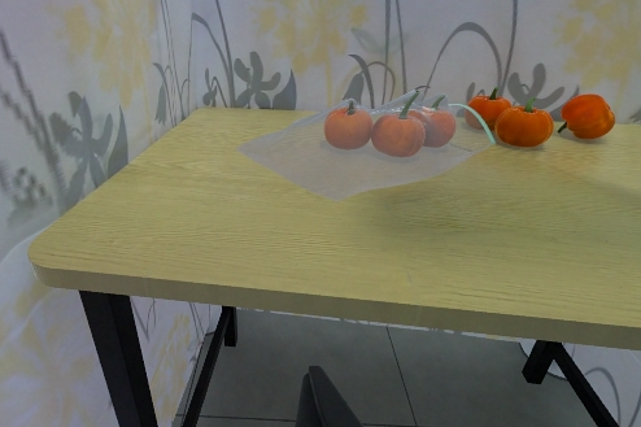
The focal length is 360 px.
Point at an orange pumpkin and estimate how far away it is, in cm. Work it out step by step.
Pixel: (522, 127)
Endpoints: (514, 106), (534, 146)
Apparent size = √((534 − 514)² + (146 − 106)²) = 45 px
True size ≈ 7.8 cm
Depth = focal length × true size / apparent size = 360 × 7.8 / 45 = 62.4 cm
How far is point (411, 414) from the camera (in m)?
0.945
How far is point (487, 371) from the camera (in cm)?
105.7
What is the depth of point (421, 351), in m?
1.120
